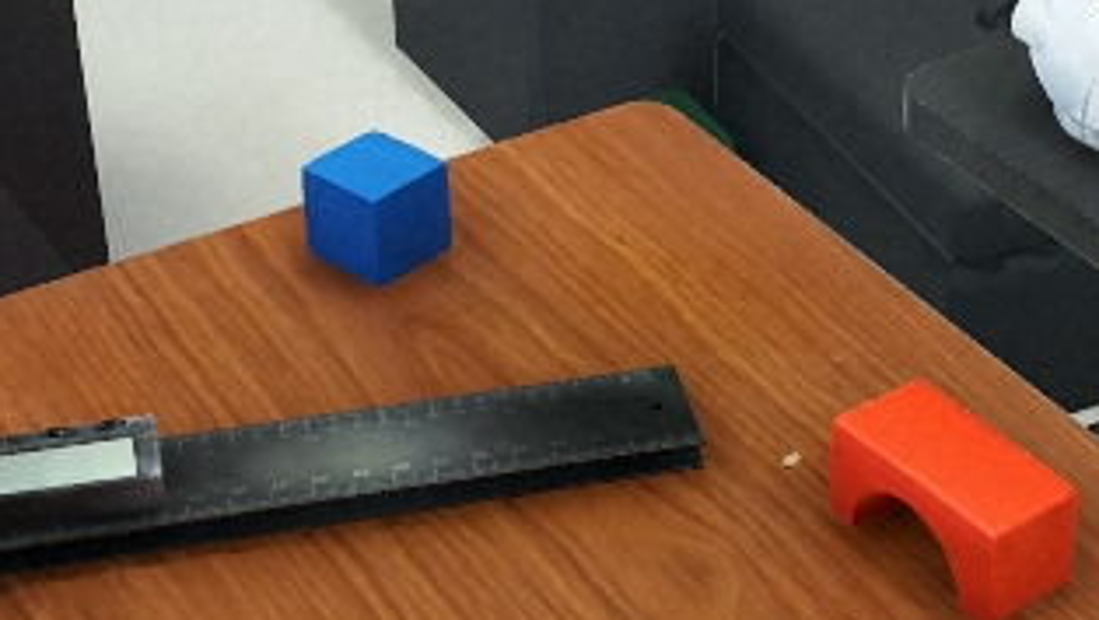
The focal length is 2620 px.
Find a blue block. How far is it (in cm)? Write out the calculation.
Position in the image: (358, 222)
Endpoints: (370, 133), (384, 286)
Apparent size = sqrt((384 - 370)**2 + (286 - 133)**2) = 154 px
Actual size ~ 4.6 cm
Depth = focal length * actual size / apparent size = 2620 * 4.6 / 154 = 78.3 cm
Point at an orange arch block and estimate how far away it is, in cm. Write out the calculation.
Position in the image: (894, 443)
Endpoints: (843, 414), (1062, 584)
Apparent size = sqrt((1062 - 843)**2 + (584 - 414)**2) = 277 px
Actual size ~ 6.8 cm
Depth = focal length * actual size / apparent size = 2620 * 6.8 / 277 = 64.3 cm
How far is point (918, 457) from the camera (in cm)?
63.7
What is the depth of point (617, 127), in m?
0.828
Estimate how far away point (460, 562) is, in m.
0.642
